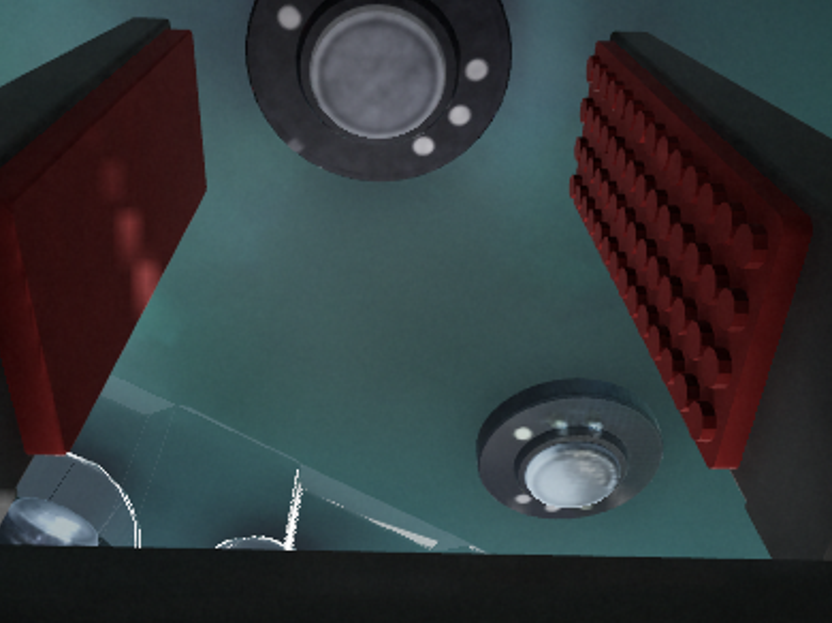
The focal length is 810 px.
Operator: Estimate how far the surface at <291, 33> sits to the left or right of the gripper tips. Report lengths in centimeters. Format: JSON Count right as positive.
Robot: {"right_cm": -1.3}
